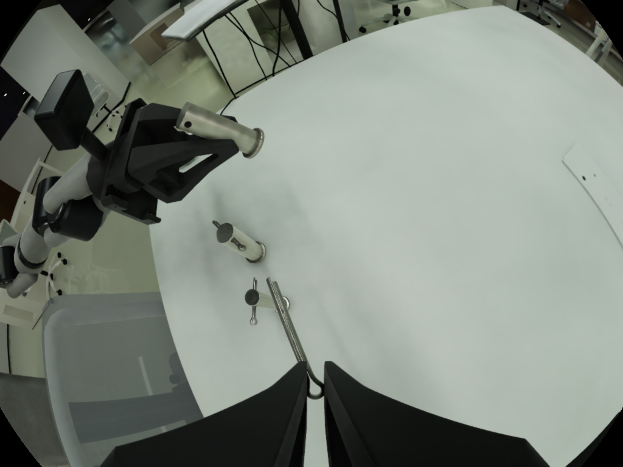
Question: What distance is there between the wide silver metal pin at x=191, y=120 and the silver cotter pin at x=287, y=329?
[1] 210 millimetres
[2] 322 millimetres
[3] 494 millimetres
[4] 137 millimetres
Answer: [4]

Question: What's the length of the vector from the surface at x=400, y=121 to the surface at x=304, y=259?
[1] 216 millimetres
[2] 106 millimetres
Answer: [1]

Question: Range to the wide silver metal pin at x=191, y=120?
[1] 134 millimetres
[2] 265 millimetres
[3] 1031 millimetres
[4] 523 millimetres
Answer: [1]

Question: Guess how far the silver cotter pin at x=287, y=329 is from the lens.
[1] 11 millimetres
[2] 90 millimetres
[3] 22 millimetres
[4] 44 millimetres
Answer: [2]

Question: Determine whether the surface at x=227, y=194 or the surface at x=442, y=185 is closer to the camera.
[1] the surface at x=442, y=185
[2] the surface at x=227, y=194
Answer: [1]

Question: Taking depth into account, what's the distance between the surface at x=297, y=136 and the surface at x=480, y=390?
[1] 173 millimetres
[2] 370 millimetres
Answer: [2]

